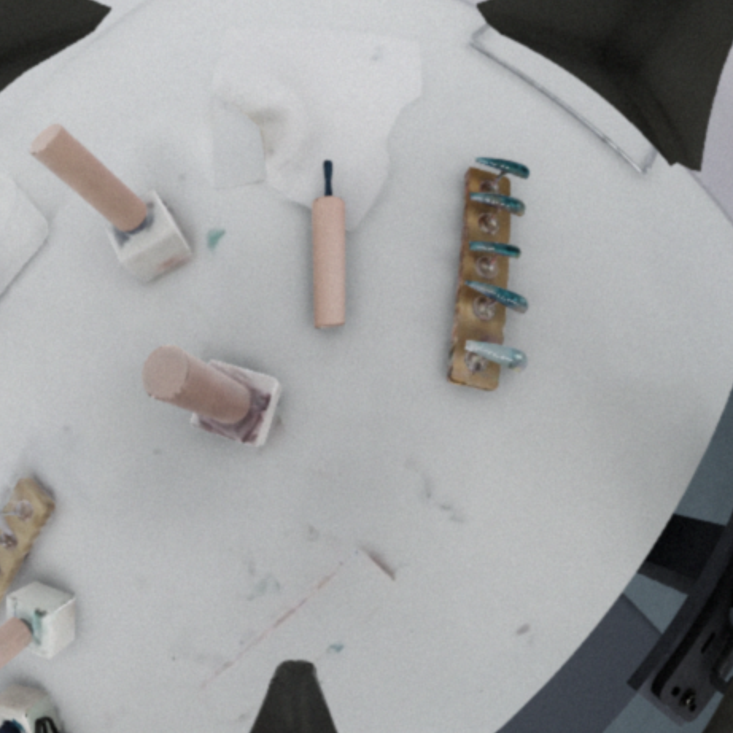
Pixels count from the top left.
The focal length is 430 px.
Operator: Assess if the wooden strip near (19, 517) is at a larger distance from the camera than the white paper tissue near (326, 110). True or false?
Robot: False
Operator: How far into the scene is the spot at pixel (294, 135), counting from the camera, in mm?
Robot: 204 mm from the camera.
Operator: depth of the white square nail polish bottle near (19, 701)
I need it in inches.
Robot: The depth is 5.0 in.
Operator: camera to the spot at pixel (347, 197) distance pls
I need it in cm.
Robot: 20.4 cm.
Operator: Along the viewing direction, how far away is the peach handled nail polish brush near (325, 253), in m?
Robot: It's 0.184 m away.
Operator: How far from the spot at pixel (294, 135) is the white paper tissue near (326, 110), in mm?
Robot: 28 mm or so.
